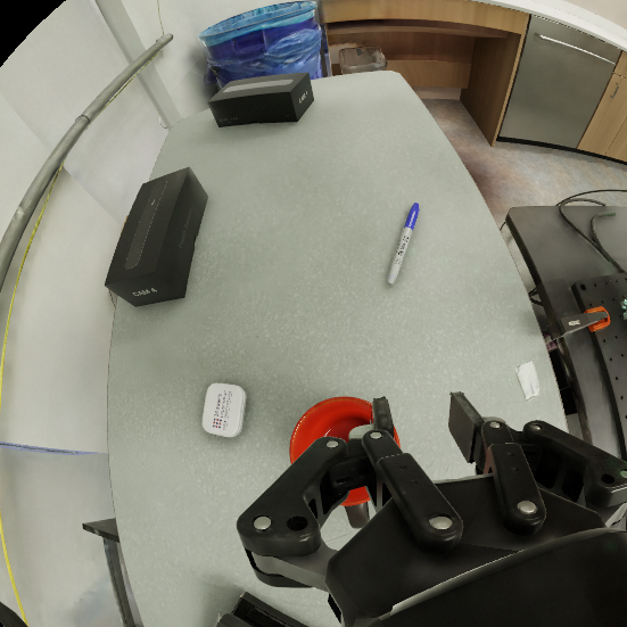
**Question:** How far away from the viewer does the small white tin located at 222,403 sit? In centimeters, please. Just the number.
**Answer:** 33.0

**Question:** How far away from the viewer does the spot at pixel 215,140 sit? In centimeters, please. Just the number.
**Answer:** 58.8

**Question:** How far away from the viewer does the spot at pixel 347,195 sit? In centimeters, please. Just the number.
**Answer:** 43.8

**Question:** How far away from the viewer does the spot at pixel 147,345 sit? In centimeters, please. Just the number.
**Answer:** 40.5

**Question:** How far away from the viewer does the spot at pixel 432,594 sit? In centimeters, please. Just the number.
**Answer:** 3.0

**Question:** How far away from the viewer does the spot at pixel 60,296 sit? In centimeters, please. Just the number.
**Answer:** 58.0

